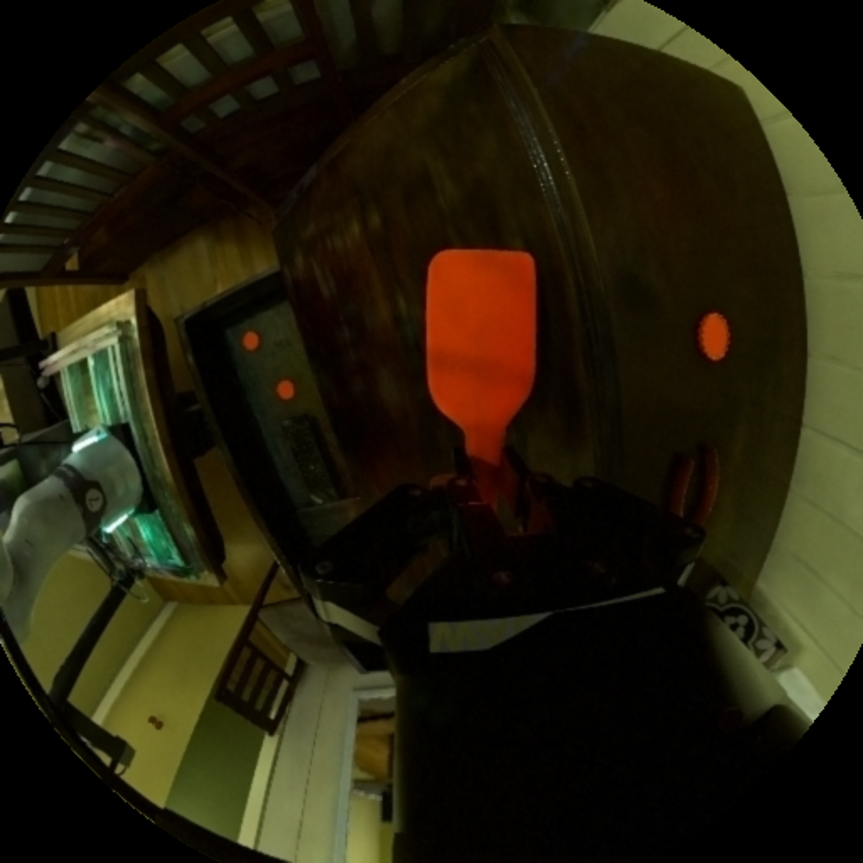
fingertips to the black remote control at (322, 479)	44 centimeters.
